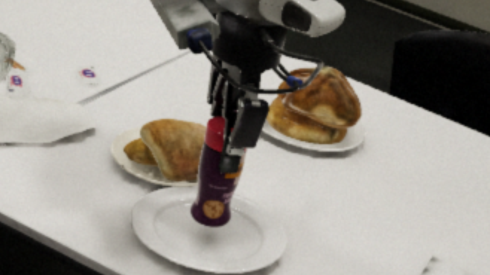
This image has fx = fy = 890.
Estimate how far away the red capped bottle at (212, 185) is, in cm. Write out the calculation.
Physical span ≈ 4.3 cm
Opposite edges: (198, 182), (235, 190)
Span in pixels = sqrt((235 - 198)^2 + (190 - 182)^2) = 38 px
Distance = focal length * physical span / span in pixels = 890 * 4.3 / 38 = 100.7 cm
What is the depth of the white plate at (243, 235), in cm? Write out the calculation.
Physical span ≈ 18.9 cm
Opposite edges: (129, 214), (285, 245)
Span in pixels = sqrt((285 - 129)^2 + (245 - 214)^2) = 159 px
Distance = focal length * physical span / span in pixels = 890 * 18.9 / 159 = 105.8 cm
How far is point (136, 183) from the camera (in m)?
1.128
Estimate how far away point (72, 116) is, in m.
1.221
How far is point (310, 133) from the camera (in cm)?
130.9
